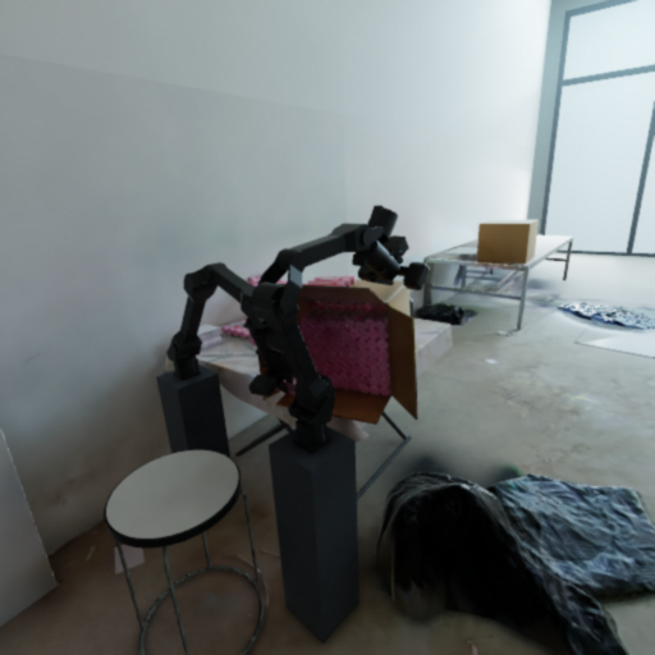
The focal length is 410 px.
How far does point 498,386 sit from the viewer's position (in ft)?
7.135

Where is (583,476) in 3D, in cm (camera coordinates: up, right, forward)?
(-55.1, 94.9, 150.9)

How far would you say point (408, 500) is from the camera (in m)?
1.052

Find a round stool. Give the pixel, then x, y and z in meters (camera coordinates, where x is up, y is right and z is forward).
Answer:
(181, 494), at (-0.374, -0.329, 0.915)

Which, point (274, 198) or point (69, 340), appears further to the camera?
point (274, 198)

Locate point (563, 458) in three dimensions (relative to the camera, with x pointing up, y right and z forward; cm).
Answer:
(-51.7, 93.1, 160.9)

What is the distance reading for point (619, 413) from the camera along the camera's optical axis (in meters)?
1.882

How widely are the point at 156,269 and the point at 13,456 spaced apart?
0.701m

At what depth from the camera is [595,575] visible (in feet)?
3.664

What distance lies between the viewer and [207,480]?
0.955 m

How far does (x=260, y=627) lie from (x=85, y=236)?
1.203 metres

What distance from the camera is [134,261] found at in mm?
1368

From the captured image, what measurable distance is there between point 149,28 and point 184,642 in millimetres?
1690

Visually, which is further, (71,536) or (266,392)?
(71,536)

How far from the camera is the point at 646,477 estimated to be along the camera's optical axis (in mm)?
1487

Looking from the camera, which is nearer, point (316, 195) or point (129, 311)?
point (129, 311)

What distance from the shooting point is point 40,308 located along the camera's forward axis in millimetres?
1170

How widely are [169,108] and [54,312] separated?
0.769 meters
